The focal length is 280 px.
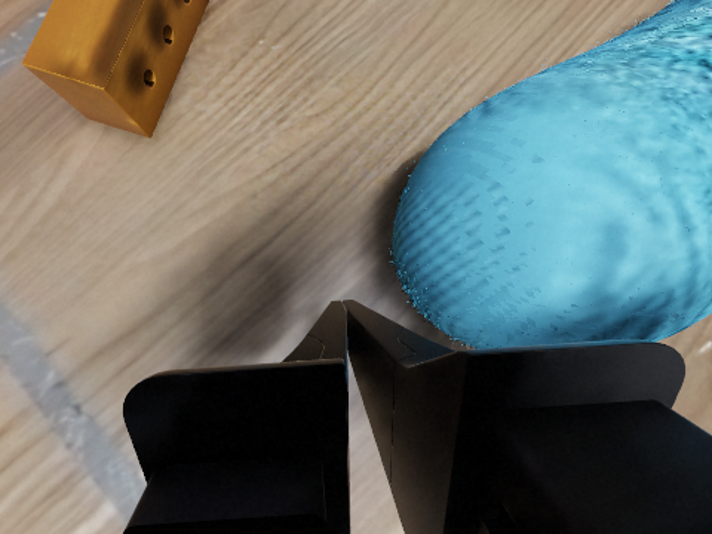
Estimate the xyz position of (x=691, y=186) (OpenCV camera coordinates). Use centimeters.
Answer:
(7.4, -1.8, 7.9)

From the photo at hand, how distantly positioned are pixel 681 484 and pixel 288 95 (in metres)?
0.195

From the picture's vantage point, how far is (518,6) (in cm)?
19.7

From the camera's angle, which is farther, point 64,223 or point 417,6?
point 417,6

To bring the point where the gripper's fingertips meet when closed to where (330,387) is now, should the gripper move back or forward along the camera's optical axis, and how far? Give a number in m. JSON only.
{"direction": "back", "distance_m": 0.075}

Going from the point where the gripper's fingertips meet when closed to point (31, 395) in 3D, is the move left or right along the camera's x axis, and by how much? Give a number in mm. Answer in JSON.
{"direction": "left", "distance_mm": 163}

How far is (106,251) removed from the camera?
0.135 metres

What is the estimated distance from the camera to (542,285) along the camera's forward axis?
0.087 m

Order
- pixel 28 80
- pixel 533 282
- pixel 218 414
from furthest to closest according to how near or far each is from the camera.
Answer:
1. pixel 28 80
2. pixel 533 282
3. pixel 218 414

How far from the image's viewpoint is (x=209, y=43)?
16.0 cm

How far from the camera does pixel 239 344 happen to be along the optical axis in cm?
14.2

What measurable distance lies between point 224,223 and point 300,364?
0.139m

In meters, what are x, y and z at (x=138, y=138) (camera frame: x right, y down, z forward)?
(-0.130, -0.075, 0.145)

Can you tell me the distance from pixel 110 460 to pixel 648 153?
235 millimetres

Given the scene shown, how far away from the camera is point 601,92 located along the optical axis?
8.8 cm

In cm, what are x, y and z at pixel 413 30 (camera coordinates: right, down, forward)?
(3.0, -14.6, 18.3)

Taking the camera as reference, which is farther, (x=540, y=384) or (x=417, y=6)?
(x=417, y=6)

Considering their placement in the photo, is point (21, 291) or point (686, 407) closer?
point (21, 291)

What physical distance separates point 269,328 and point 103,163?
5.37 inches

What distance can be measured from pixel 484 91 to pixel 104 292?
249 millimetres

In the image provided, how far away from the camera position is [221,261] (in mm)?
145

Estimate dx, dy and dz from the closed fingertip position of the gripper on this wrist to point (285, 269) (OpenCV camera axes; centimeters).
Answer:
(-3.4, -1.7, 4.1)

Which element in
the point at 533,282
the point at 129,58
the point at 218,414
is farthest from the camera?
the point at 129,58

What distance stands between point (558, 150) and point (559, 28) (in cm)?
17.9

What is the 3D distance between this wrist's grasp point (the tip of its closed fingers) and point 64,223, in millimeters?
166

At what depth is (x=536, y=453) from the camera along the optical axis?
0.117 ft

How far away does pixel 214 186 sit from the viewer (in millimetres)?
150
